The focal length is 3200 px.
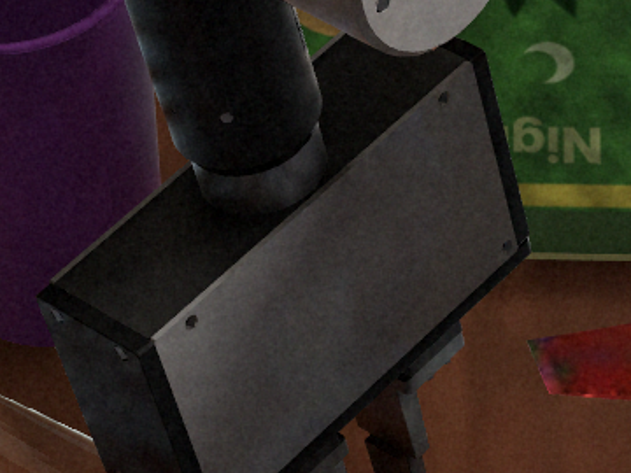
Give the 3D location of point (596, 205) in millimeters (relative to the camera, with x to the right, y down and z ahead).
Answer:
(96, -10, 1090)

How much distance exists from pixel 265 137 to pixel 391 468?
168 millimetres

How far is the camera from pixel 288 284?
35.27 inches

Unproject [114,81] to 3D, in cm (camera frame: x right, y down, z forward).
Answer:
(-6.2, -4.8, 99.5)

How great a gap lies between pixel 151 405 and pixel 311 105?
0.09 meters

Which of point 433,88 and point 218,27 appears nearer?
point 218,27

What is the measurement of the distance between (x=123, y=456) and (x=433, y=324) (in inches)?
4.06

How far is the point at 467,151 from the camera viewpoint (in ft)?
3.06

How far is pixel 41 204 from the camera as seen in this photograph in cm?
102.4

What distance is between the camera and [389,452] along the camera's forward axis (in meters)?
0.99

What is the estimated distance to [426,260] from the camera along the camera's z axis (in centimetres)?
93.8

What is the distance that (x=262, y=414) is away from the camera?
910 millimetres

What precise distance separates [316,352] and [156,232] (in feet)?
0.20

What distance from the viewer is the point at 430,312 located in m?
0.95

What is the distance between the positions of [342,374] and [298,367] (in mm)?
21

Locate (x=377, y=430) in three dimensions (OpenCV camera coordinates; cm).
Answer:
(1.9, 6.0, 99.5)

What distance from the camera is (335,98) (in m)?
0.92

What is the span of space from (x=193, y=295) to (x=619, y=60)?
29.9 cm

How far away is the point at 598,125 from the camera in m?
1.11
